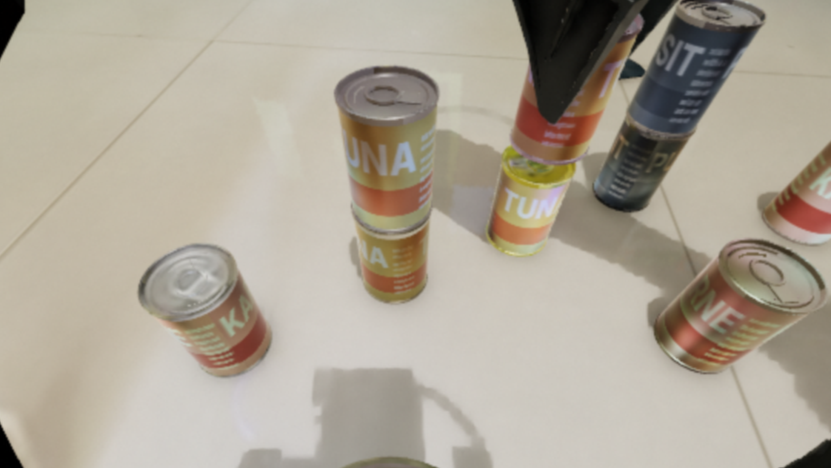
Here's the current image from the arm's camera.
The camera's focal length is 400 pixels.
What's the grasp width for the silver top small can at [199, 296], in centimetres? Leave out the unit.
5.3
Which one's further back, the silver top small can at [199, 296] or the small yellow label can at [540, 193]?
small yellow label can
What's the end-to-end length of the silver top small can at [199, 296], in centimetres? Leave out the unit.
9.2
